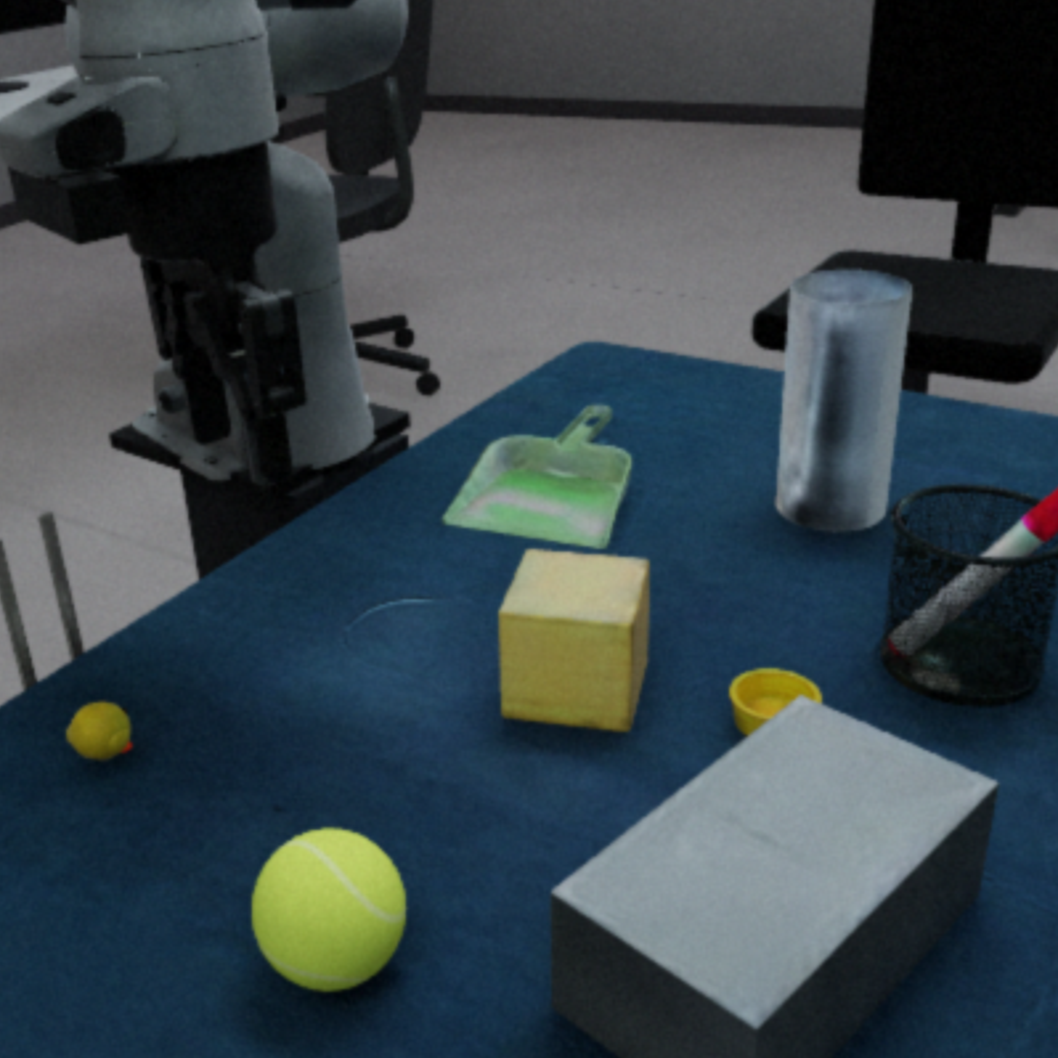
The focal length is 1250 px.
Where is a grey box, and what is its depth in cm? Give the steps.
Location: (802, 812)
Edges: (618, 1057), (903, 741)
Apparent size = sqrt((903 - 618)^2 + (1057 - 741)^2) = 426 px
Actual size: about 18.8 cm
Distance = focal length * actual size / apparent size = 1250 * 18.8 / 426 = 55.2 cm
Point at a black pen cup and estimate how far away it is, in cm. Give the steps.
Location: (932, 672)
Edges: (967, 704), (985, 485)
Apparent size = sqrt((985 - 967)^2 + (704 - 485)^2) = 220 px
Actual size: about 12.5 cm
Distance = focal length * actual size / apparent size = 1250 * 12.5 / 220 = 71.0 cm
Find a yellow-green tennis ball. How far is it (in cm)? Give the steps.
Location: (330, 881)
Edges: (328, 829), (328, 991)
Apparent size = 991 - 829 = 162 px
Actual size: about 6.5 cm
Distance = focal length * actual size / apparent size = 1250 * 6.5 / 162 = 50.2 cm
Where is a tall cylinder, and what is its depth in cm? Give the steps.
Location: (815, 454)
Edges: (824, 530), (853, 271)
Apparent size = sqrt((853 - 824)^2 + (530 - 271)^2) = 261 px
Actual size: about 17.8 cm
Distance = focal length * actual size / apparent size = 1250 * 17.8 / 261 = 85.2 cm
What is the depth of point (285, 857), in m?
0.524
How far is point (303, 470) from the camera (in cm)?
99.8
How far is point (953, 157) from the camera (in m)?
2.166
